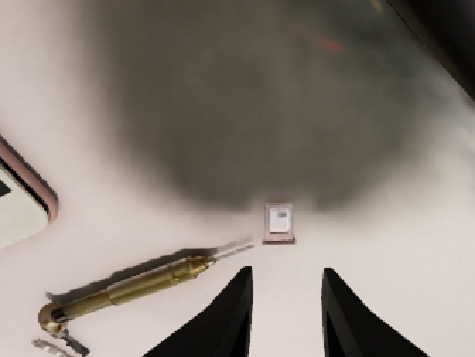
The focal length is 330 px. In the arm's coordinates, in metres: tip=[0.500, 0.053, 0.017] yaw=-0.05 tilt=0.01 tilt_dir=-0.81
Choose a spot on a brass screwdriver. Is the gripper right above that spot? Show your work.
Brass screwdriver: pixel (130, 289)
Spot straight below the gripper: (287, 228)
Offset right in the image ≈ -0.072 m
Offset up in the image ≈ -0.029 m
Image right, in the arm's axes = (cos(yaw), sin(yaw)) = (cos(-0.05), sin(-0.05)) = (0.999, -0.050)
Image up, in the arm's axes = (-sin(yaw), cos(yaw)) = (0.050, 0.999)
Move = offset right × image right + offset up × image up = -0.072 × (0.999, -0.050) + (-0.029) × (0.050, 0.999) = (-0.073, -0.025) m
Target = tip + move = (0.500, 0.053) + (-0.073, -0.025) = (0.427, 0.028) m
Length of the move = √((-0.073)² + (-0.025)²) = 0.077 m
Lined up (within 0.02 m)? 0.077 ≥ 0.02, so no
